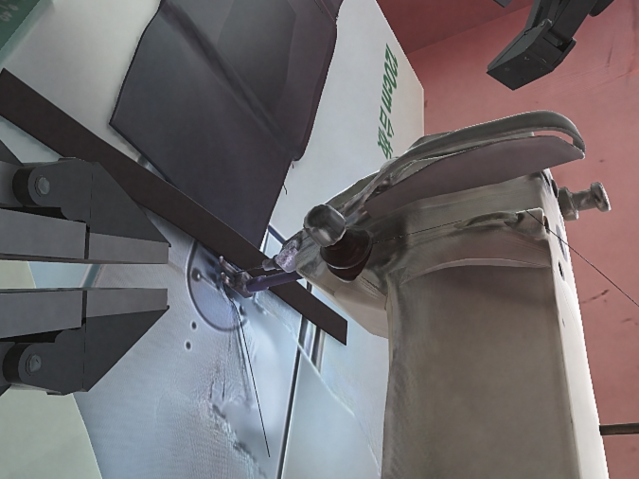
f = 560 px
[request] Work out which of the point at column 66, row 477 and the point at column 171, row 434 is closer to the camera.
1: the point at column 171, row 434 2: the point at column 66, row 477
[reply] 2: the point at column 66, row 477
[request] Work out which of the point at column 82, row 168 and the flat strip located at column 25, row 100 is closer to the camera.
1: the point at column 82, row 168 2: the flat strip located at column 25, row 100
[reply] 1: the point at column 82, row 168
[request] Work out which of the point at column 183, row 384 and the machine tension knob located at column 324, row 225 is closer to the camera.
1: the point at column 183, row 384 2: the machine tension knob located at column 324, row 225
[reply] 2: the machine tension knob located at column 324, row 225
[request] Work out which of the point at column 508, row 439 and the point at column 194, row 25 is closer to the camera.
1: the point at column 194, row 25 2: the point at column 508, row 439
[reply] 2: the point at column 508, row 439
